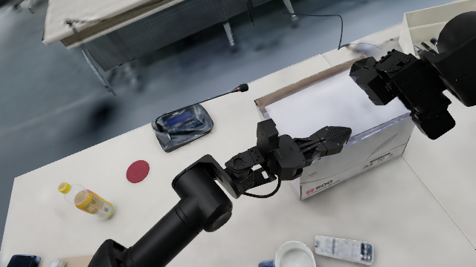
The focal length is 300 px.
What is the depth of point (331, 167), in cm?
75.9
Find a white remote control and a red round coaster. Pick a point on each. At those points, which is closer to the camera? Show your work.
White remote control: at (339, 246), depth ≈ 76.8 cm
Red round coaster: at (142, 169), depth ≈ 108.0 cm
Comparison: 76.8 < 108.0
Closer to the camera: white remote control
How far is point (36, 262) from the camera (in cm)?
97.2
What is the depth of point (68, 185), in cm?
85.6
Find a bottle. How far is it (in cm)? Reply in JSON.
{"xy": [94, 207], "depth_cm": 93.4}
